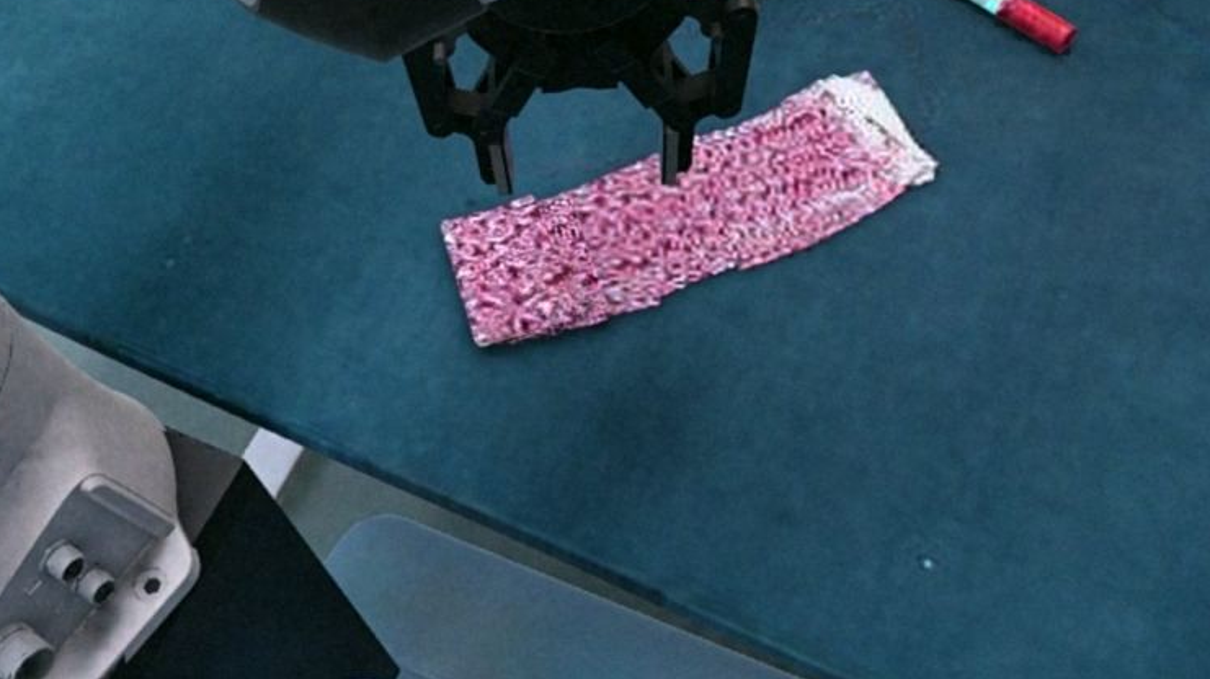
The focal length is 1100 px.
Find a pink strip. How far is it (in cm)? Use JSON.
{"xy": [657, 239], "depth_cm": 61.6}
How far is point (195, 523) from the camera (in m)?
0.534
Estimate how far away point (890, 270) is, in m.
0.592
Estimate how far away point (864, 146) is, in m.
0.633
